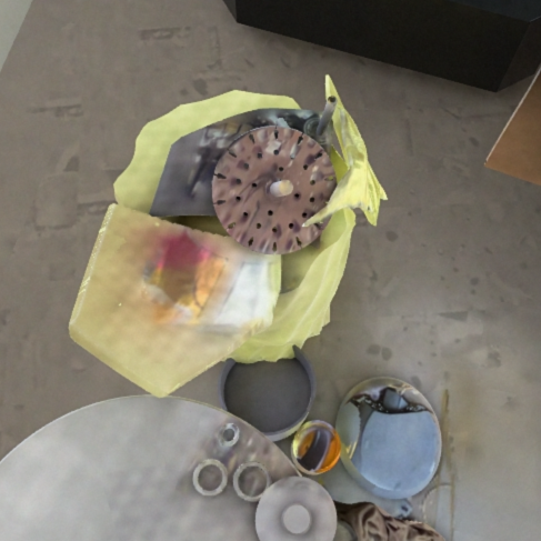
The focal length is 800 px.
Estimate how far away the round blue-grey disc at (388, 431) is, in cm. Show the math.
True span ≈ 17.9 cm
Edges: (379, 376), (399, 498)
Span in pixels = √((399 - 379)² + (498 - 376)²) = 124 px
Depth = focal length × true span / span in pixels = 800 × 17.9 / 124 = 115.5 cm
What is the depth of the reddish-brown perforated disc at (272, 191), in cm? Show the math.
True span ≈ 13.0 cm
Edges: (262, 253), (284, 126)
Span in pixels = √((284 - 262)² + (253 - 126)²) = 129 px
Depth = focal length × true span / span in pixels = 800 × 13.0 / 129 = 80.6 cm
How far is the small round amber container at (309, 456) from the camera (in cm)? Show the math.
True span ≈ 7.8 cm
Edges: (304, 471), (328, 423)
Span in pixels = √((328 - 304)² + (471 - 423)²) = 54 px
Depth = focal length × true span / span in pixels = 800 × 7.8 / 54 = 115.6 cm
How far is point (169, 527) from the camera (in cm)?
73.3
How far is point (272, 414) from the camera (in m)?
1.160
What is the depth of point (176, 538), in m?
0.730
